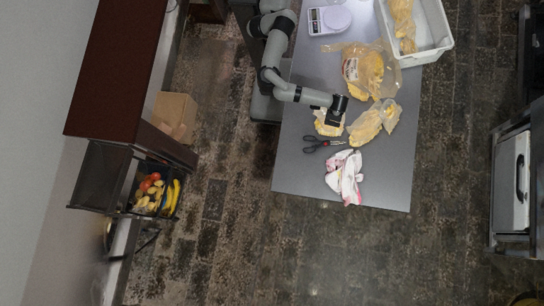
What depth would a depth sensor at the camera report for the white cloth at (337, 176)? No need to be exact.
1.7 m
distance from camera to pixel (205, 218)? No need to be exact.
2.6 m
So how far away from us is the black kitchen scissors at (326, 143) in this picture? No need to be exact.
1.7 m
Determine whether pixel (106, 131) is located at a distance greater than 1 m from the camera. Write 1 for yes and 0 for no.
1
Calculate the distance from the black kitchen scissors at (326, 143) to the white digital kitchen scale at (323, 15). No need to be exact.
0.7 m
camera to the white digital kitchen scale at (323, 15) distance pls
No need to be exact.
1.8 m
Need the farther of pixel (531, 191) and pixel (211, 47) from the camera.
pixel (211, 47)
